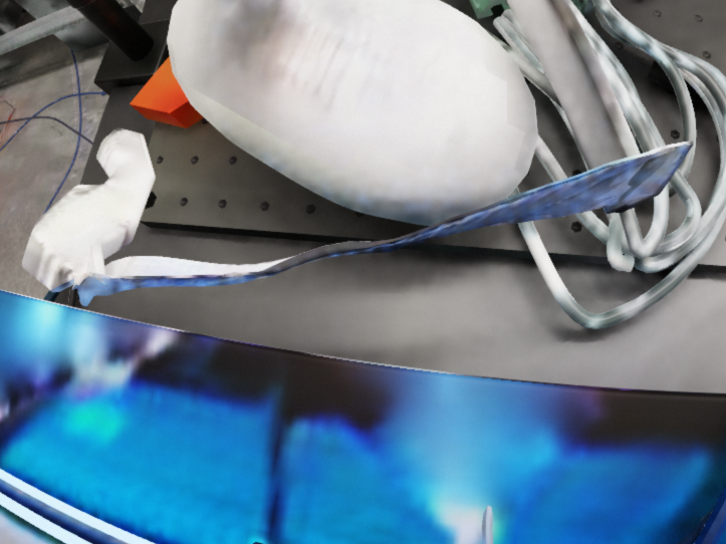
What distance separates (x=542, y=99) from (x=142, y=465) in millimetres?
237

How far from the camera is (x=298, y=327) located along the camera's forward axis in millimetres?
262

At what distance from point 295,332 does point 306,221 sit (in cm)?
5.5

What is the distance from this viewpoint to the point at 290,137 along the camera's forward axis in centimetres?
18.7

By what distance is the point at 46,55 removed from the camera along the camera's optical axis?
4.929 ft

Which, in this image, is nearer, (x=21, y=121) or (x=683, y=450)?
(x=683, y=450)

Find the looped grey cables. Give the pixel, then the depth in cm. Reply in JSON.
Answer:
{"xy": [706, 230], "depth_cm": 19.6}

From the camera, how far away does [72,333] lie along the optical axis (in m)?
0.18

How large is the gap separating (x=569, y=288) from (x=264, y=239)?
15.5 cm

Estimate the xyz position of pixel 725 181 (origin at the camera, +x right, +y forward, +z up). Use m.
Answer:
(0.159, 0.195, 0.036)

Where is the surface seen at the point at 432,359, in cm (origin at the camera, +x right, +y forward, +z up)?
(3.2, 24.2, -4.0)

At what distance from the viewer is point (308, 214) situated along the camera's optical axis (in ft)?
0.86

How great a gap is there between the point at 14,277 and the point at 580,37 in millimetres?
1554

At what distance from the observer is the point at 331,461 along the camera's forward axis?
0.15 metres

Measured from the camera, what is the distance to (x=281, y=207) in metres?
0.27

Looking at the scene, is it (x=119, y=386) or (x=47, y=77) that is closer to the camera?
(x=119, y=386)

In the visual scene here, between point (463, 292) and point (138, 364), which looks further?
point (463, 292)

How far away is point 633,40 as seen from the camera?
216 mm

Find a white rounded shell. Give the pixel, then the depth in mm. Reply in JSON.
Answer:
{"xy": [348, 80], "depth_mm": 169}
